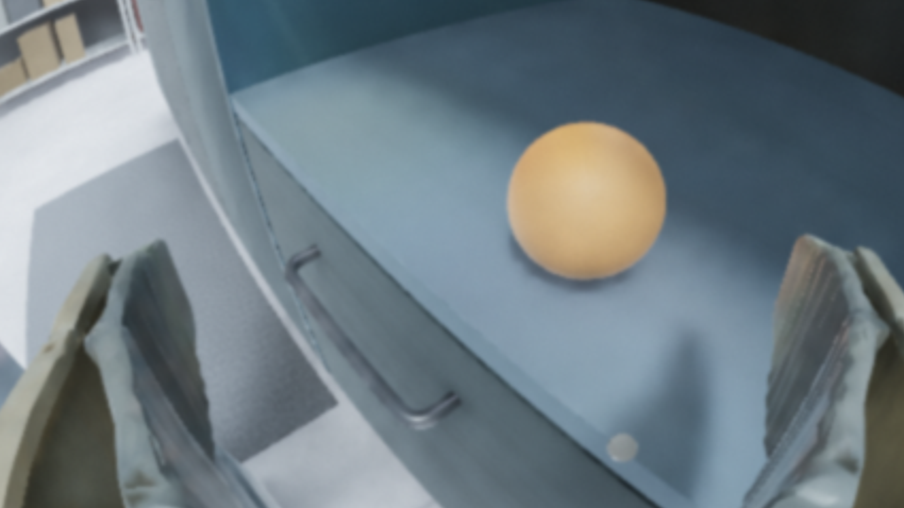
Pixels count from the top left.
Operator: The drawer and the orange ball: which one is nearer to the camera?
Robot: The orange ball.
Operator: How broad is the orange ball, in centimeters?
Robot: Roughly 6.3 cm.
